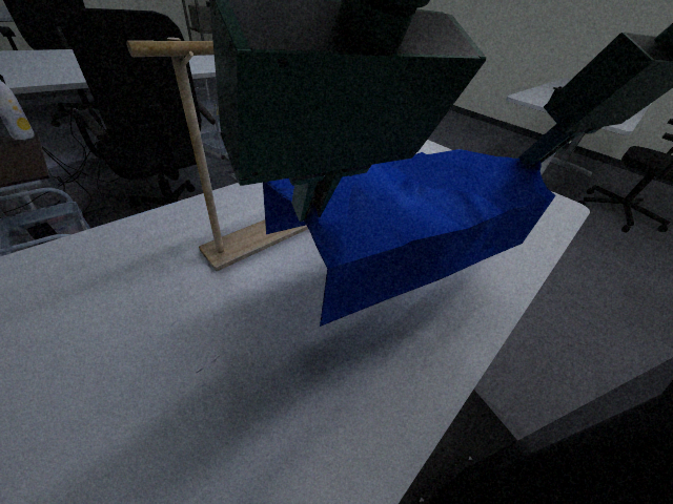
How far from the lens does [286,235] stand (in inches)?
26.39

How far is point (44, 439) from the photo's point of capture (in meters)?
0.36

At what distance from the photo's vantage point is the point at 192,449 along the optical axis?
1.200 feet

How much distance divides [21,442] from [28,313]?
22.0cm

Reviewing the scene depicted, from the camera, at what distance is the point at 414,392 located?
44.7 centimetres

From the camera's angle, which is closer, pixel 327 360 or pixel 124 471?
pixel 124 471

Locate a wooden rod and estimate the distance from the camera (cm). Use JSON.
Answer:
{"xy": [207, 50], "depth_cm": 37.5}

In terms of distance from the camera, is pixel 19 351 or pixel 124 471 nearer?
pixel 124 471

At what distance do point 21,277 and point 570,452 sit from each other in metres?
0.87

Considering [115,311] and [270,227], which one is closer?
[270,227]

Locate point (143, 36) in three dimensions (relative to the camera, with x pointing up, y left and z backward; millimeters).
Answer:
(819, 731, -1089)

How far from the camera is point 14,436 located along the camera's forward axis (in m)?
0.36

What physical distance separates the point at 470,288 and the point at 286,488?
493mm

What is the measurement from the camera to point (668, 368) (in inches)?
11.32

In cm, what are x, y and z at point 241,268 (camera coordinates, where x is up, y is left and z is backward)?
(-3.4, 19.8, -59.9)

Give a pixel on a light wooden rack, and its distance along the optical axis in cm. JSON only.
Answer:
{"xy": [241, 240], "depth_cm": 63.9}

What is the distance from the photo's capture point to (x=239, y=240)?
2.095 ft

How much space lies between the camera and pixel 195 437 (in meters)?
0.38

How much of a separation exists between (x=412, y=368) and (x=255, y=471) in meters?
0.27
